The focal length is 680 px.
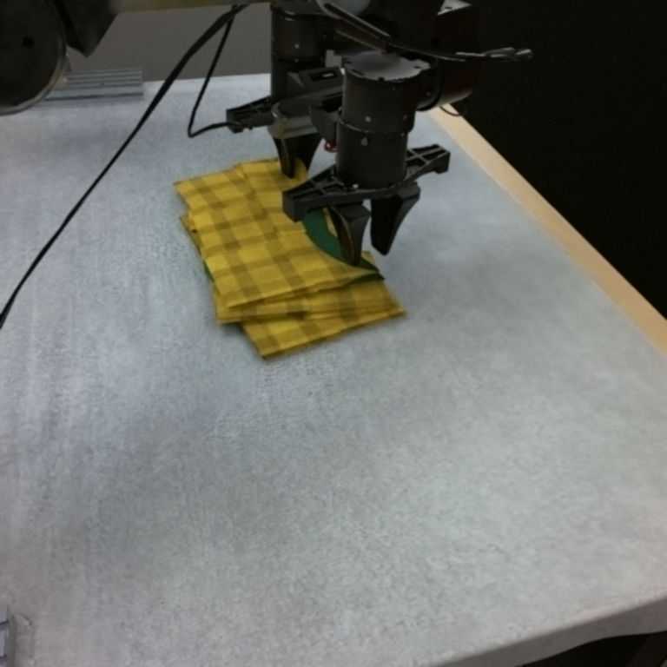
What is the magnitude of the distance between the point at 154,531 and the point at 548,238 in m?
0.497

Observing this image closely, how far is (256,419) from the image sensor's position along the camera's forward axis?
1.704 ft

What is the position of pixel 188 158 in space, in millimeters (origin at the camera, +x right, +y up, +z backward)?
(-177, 215, -834)

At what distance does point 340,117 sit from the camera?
1.752ft

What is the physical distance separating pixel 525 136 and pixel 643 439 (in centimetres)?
103.6

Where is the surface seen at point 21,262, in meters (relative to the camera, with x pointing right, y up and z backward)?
(-0.305, 0.069, -0.663)

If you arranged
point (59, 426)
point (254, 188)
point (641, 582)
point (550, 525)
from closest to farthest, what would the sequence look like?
point (641, 582) < point (550, 525) < point (59, 426) < point (254, 188)

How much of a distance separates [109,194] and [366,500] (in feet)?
1.604

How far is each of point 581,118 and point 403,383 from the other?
874mm

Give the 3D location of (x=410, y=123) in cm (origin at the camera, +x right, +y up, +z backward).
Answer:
(5.8, 15.9, -51.6)

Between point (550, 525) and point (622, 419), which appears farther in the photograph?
point (622, 419)

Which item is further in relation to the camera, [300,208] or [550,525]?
[300,208]

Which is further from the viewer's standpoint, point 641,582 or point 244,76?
point 244,76

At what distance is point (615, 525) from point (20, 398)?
0.446m

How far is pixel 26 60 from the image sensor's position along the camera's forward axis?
300 millimetres

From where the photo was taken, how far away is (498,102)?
59.09 inches

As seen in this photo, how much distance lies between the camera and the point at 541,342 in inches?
23.36

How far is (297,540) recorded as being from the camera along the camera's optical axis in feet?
1.449

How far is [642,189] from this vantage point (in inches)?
42.54

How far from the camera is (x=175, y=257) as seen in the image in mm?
676

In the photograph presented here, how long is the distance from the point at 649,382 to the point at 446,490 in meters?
0.211

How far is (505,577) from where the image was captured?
0.426 meters

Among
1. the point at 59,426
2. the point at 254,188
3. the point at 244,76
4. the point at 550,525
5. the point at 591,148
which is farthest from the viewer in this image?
the point at 591,148
